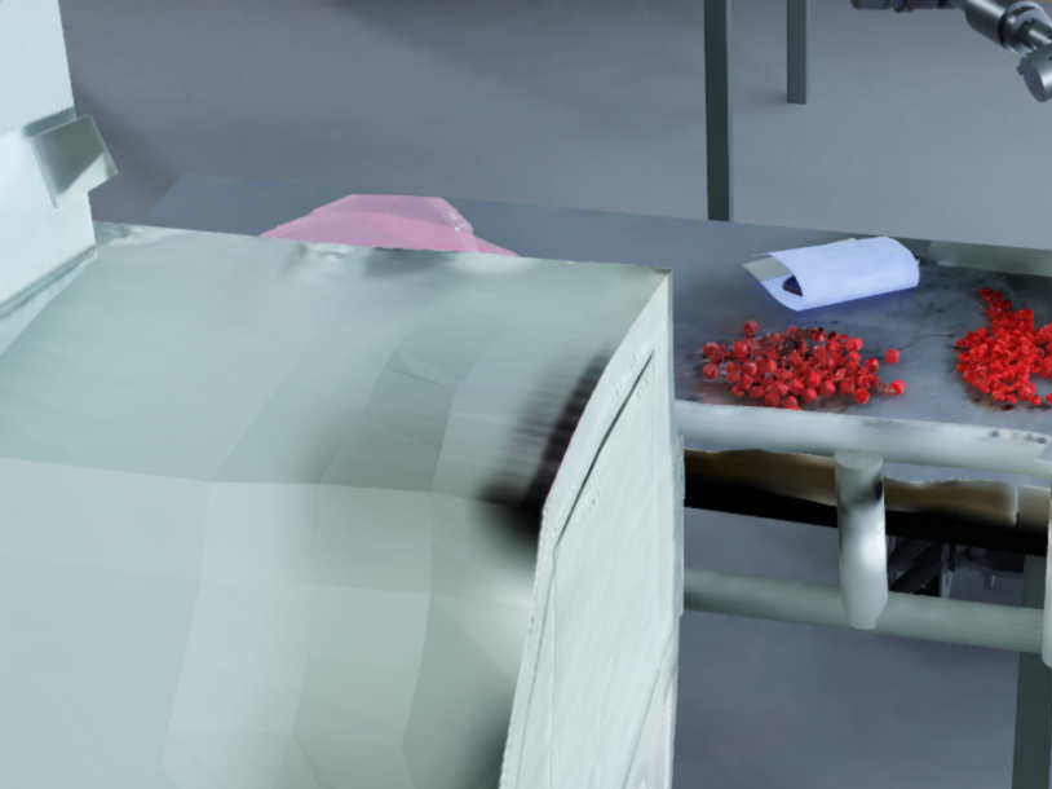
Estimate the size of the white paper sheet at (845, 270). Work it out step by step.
Actual size ≈ 17.6 cm
Opposite edges: (763, 285), (914, 258)
Apparent size = sqrt((914 - 763)^2 + (285 - 258)^2) = 153 px
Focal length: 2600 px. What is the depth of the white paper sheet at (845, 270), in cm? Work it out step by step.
Distance from the camera = focal length * actual size / apparent size = 2600 * 17.6 / 153 = 299.1 cm
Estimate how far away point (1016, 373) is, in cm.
279.5
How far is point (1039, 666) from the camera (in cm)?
272.9
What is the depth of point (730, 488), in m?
2.644
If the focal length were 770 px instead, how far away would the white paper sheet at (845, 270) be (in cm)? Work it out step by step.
Distance from the camera = focal length * actual size / apparent size = 770 * 17.6 / 153 = 88.6 cm
